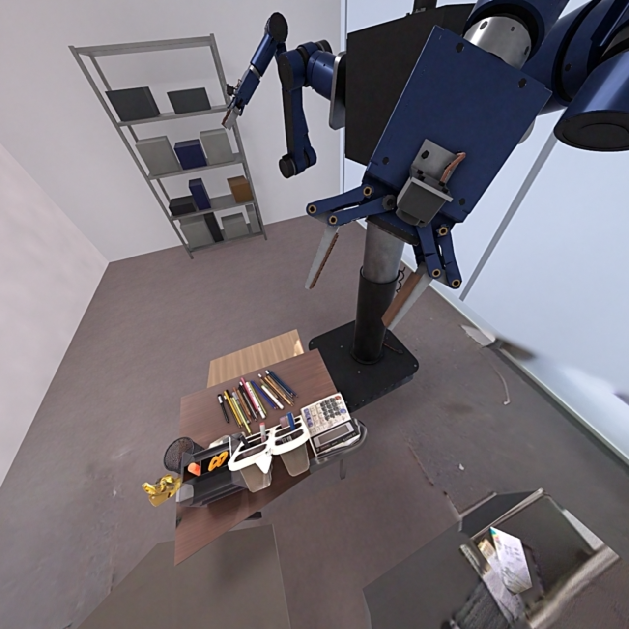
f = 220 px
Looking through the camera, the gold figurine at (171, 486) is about 576 mm away.
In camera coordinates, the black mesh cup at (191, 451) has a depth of 755 mm.
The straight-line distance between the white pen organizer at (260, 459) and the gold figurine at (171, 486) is 274 mm.
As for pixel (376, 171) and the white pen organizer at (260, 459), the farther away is the white pen organizer at (260, 459).
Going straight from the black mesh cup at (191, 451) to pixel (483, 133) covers 997 mm.
